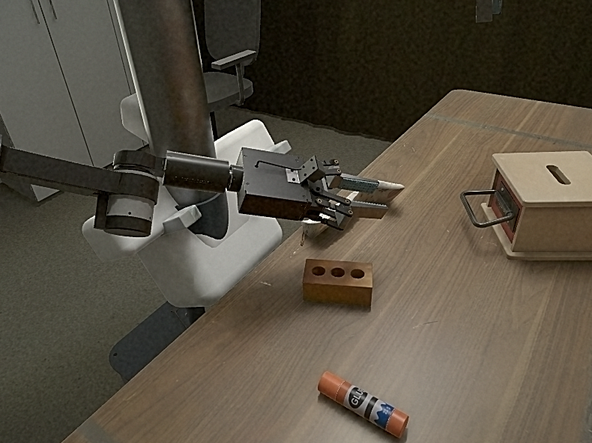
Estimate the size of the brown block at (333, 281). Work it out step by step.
Physical size: about 9.9 cm
Edges: (302, 280), (372, 284)
Size in pixels = sqrt((372 - 302)^2 + (284 - 280)^2) = 70 px
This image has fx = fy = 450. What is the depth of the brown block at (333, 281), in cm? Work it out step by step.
Distance = focal length * physical size / size in pixels = 450 * 9.9 / 70 = 63.6 cm
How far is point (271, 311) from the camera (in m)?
0.68
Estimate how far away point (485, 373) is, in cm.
56.1
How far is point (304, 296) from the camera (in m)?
0.68
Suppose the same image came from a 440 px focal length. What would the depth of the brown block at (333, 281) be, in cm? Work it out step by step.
Distance = focal length * physical size / size in pixels = 440 * 9.9 / 70 = 62.2 cm
